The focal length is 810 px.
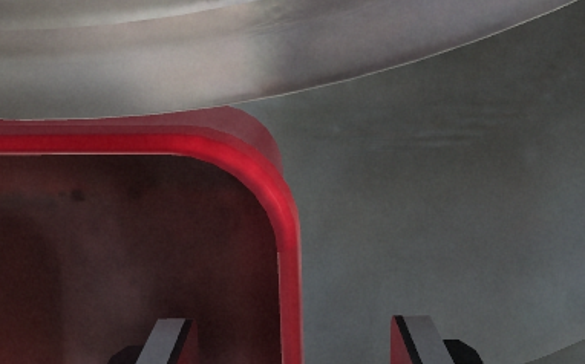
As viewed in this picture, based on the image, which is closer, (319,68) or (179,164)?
(319,68)

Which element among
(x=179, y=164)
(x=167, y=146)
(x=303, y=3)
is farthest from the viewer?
(x=179, y=164)

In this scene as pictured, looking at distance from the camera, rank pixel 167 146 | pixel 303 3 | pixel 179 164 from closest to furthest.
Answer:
pixel 303 3 → pixel 167 146 → pixel 179 164

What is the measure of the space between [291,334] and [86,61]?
63 mm

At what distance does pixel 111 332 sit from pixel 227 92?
3.25 inches

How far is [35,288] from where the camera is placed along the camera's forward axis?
0.169 meters

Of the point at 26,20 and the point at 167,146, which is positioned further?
the point at 167,146

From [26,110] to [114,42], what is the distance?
1.6 cm

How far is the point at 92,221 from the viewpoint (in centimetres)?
16.3

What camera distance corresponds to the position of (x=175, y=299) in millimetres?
165

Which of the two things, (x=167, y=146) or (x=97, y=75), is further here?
(x=167, y=146)

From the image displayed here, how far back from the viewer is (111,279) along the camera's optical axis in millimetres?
166

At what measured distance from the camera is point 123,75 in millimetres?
104

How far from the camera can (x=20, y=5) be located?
99 mm

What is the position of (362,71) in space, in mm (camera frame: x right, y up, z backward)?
(9, 14, -103)

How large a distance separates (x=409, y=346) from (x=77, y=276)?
7.1 centimetres

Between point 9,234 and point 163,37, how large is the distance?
0.272 ft

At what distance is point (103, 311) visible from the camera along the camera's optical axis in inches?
6.62

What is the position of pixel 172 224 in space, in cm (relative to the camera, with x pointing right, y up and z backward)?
(-2.4, -0.8, -16.1)

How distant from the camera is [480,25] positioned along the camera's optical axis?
9.9 cm

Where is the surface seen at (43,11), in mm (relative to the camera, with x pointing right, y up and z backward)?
(-30, 21, -99)

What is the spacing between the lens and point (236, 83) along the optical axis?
0.341ft
